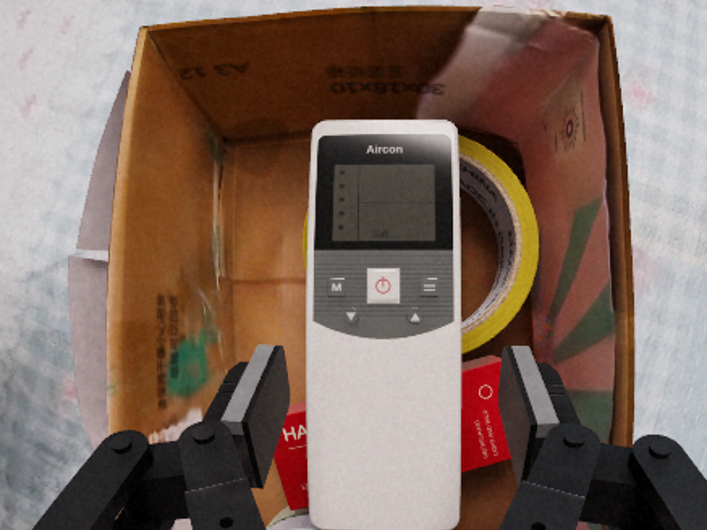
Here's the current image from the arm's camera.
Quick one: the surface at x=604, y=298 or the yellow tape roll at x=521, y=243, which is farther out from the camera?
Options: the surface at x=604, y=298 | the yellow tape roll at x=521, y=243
the yellow tape roll at x=521, y=243
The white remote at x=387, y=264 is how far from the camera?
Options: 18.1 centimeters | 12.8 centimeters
18.1 centimeters
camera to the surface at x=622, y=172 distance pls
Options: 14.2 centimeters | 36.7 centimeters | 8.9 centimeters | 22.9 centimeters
14.2 centimeters
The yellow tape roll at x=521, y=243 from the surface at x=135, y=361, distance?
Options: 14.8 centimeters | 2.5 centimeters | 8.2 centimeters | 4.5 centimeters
14.8 centimeters
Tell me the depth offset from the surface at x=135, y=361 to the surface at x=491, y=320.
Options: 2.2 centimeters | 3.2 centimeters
3.2 centimeters
